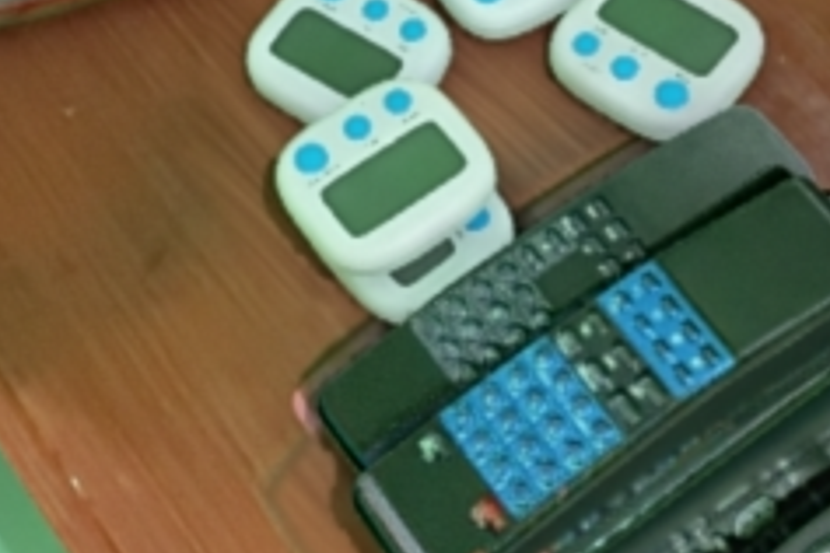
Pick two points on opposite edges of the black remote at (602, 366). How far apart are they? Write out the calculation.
Physical span ≈ 4.9 cm
Opposite edges: (568, 319), (655, 437)
Apparent span = √((655 - 568)² + (437 - 319)²) = 147 px
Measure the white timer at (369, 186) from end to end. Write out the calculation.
Physical span ≈ 7.3 cm
Opposite edges: (304, 230), (467, 122)
Apparent span = √((467 - 304)² + (230 - 122)²) = 196 px
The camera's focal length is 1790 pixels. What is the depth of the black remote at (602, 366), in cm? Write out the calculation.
Distance = focal length × physical span / apparent span = 1790 × 4.9 / 147 = 59.7 cm
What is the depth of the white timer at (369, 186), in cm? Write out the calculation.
Distance = focal length × physical span / apparent span = 1790 × 7.3 / 196 = 66.7 cm
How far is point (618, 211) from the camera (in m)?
0.643
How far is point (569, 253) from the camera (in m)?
0.639
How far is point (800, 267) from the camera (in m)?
0.597
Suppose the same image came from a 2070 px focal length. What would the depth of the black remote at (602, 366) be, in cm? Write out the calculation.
Distance = focal length × physical span / apparent span = 2070 × 4.9 / 147 = 69.0 cm
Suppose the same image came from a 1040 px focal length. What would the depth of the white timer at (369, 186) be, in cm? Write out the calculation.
Distance = focal length × physical span / apparent span = 1040 × 7.3 / 196 = 38.7 cm
